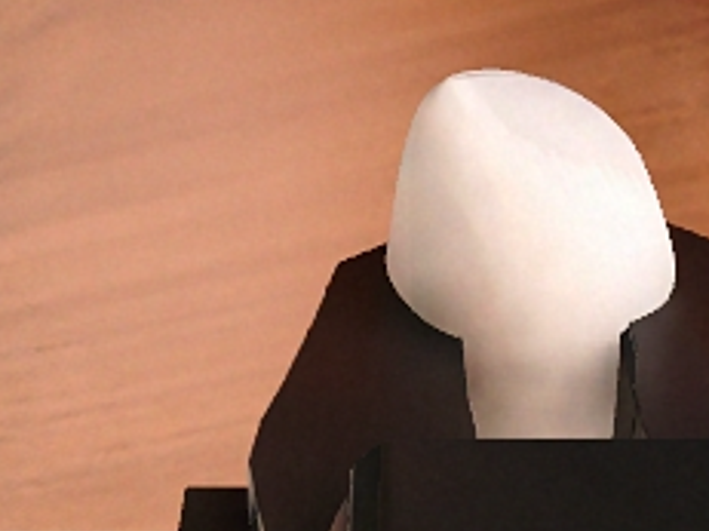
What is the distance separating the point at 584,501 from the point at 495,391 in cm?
5.6

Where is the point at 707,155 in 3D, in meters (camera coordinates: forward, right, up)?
(0.216, 0.046, 0.014)

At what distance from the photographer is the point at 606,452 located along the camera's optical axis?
91mm

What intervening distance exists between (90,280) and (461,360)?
0.101 metres

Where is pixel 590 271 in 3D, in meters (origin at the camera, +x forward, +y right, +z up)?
(0.141, 0.020, -0.001)

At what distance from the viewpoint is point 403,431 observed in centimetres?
13.1

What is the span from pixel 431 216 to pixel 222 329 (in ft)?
0.312

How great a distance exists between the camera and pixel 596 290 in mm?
141

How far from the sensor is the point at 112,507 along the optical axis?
0.252m

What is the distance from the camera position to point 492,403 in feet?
0.474

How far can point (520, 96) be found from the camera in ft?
0.473

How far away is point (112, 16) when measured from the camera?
20.7cm

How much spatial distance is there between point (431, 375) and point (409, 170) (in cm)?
1.9

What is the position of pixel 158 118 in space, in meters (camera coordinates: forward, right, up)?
(0.215, -0.025, 0.019)

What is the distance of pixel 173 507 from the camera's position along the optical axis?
252 millimetres

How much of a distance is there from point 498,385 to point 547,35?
0.076 metres

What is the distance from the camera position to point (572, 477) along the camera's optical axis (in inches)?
3.52
